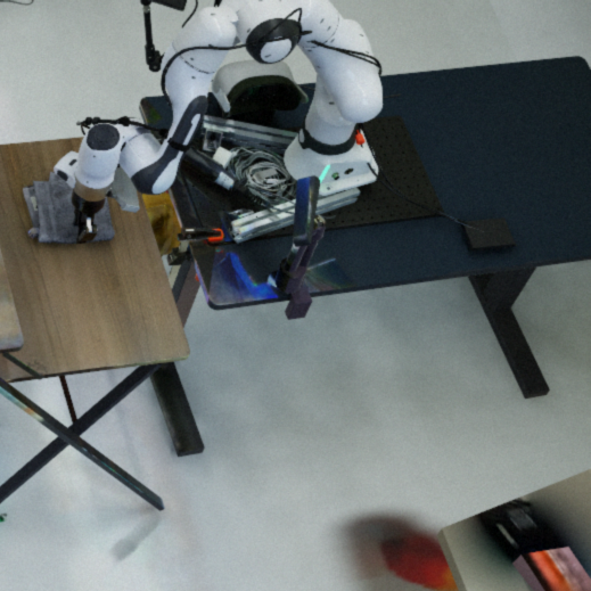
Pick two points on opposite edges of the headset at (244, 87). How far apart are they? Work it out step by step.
Actual size ≈ 19.7 cm
Edge pixels: (211, 91), (295, 82)
Apparent size = √((295 - 211)² + (91 - 82)²) = 84 px
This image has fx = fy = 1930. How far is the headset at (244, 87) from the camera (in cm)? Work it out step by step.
Distance from the camera = focal length × actual size / apparent size = 1930 × 19.7 / 84 = 452.6 cm
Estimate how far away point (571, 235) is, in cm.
463.6
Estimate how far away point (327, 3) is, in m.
4.020
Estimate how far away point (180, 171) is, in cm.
449.6
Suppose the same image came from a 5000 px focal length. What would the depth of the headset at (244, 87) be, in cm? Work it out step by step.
Distance from the camera = focal length × actual size / apparent size = 5000 × 19.7 / 84 = 1172.6 cm
